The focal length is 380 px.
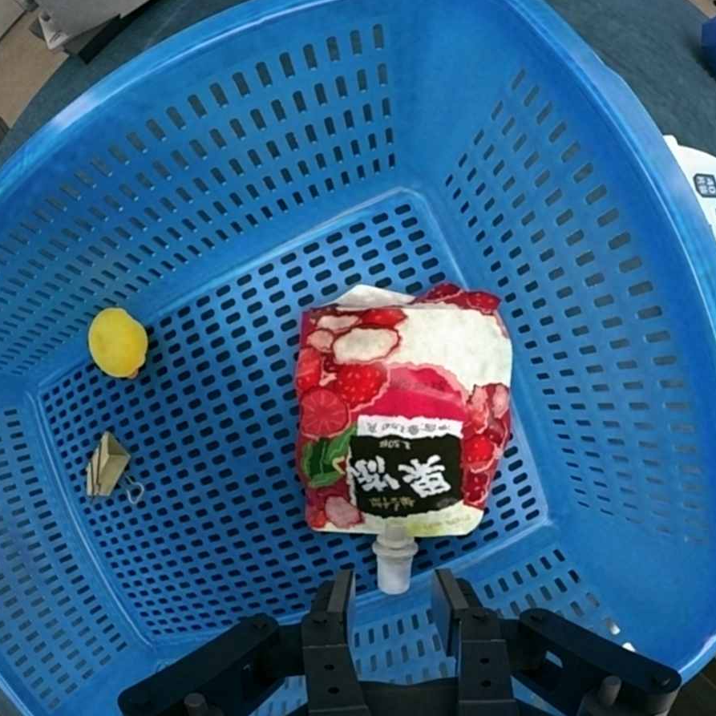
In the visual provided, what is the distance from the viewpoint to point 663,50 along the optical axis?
0.537ft

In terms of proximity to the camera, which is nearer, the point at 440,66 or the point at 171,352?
the point at 440,66

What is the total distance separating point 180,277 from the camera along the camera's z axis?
0.17 m

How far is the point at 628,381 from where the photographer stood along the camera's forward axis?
9.8 centimetres

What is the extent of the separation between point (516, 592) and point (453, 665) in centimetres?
4.4

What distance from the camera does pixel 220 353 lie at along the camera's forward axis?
17.2cm

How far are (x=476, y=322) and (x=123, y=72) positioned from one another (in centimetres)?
15.2

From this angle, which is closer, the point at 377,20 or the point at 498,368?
the point at 377,20

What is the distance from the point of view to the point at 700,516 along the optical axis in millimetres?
76

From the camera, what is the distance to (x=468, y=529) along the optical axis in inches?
5.86

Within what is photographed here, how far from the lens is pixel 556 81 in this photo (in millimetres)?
73

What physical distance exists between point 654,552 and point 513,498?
74 millimetres

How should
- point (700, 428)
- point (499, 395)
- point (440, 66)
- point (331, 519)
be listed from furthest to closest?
point (331, 519)
point (499, 395)
point (440, 66)
point (700, 428)

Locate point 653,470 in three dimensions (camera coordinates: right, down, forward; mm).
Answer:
(99, 38, 95)

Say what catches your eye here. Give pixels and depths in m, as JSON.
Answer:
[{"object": "red pouch", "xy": [422, 406], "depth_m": 0.141}, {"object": "gold binder clip", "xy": [97, 483], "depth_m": 0.148}, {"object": "blue basket", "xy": [454, 46], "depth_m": 0.093}, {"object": "small yellow toy duckling", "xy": [108, 344], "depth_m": 0.144}]

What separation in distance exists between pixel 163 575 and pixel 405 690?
0.17 m

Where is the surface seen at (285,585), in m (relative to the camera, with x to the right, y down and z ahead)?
(-0.039, 0.120, 0.171)

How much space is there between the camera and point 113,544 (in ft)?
0.57
